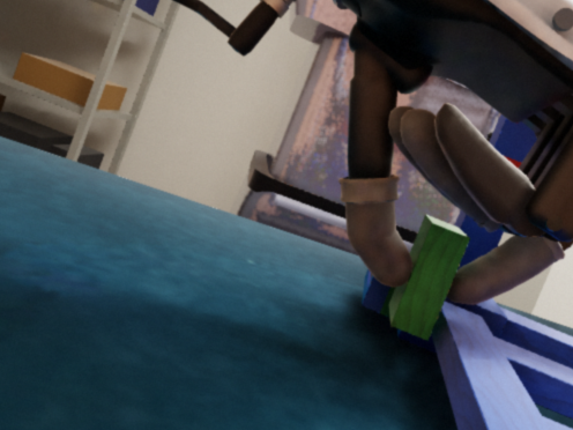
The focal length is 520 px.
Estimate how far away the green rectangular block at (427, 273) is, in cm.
20.4
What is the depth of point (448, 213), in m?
0.503
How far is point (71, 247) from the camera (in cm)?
20.3
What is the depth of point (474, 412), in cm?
14.2
